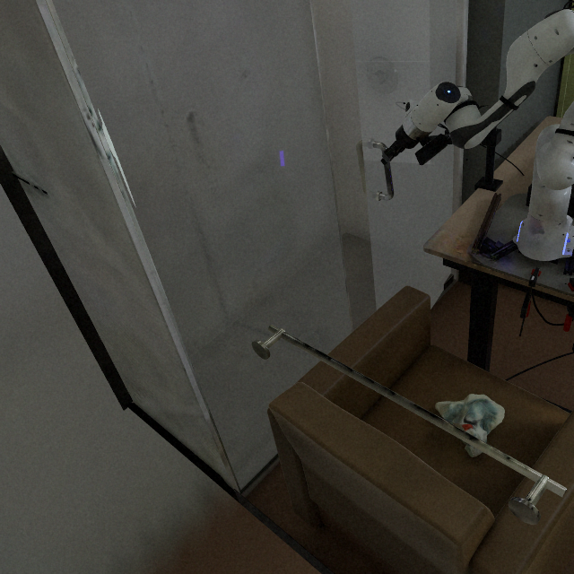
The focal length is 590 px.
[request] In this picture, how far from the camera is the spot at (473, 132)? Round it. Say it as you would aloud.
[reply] one hundred sixty-four centimetres
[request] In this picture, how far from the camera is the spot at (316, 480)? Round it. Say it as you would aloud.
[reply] one hundred seventy-four centimetres
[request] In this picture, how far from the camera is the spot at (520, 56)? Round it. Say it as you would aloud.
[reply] one hundred fifty-two centimetres
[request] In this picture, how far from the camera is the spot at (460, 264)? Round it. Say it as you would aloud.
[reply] two hundred two centimetres
